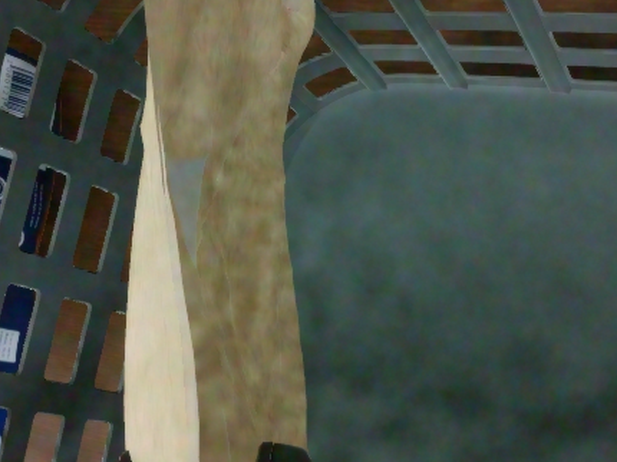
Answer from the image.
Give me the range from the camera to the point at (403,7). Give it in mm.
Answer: 335 millimetres
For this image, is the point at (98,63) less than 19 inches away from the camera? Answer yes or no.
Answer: Yes
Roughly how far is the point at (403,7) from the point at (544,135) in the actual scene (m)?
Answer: 0.080 metres
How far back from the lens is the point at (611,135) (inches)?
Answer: 14.7 inches
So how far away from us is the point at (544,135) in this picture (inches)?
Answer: 15.1 inches
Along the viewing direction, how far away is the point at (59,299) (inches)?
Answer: 12.9 inches
